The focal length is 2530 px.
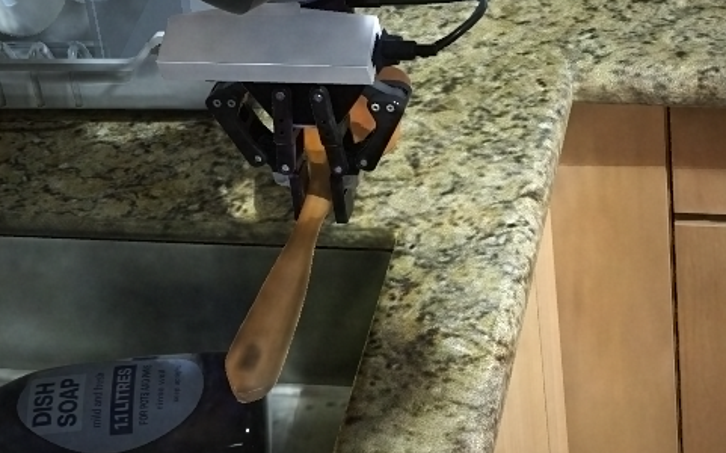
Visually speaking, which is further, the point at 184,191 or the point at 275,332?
the point at 184,191

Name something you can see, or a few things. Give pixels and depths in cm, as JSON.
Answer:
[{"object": "brown wooden spatula", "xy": [251, 366], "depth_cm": 155.5}]

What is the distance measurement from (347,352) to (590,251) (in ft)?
0.93

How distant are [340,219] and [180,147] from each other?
0.23 meters

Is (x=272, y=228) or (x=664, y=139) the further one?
(x=664, y=139)

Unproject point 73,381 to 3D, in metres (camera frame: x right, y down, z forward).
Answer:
(-0.208, 0.111, 1.815)

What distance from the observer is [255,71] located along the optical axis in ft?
4.99

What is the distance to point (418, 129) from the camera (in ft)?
6.08

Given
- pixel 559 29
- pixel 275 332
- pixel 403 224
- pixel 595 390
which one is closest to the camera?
pixel 275 332

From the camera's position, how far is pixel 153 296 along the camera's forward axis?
6.046 ft

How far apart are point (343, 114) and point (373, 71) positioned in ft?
0.40

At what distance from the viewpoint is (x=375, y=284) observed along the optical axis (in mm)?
1794

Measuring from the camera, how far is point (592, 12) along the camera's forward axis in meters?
1.95

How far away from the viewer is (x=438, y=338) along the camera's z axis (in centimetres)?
166.3

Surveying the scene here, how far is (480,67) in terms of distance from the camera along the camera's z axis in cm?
190.8

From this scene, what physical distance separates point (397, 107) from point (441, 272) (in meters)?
0.15

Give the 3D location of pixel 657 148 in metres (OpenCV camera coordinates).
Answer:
(0.228, -0.060, 1.958)

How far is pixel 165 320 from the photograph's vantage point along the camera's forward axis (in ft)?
6.09
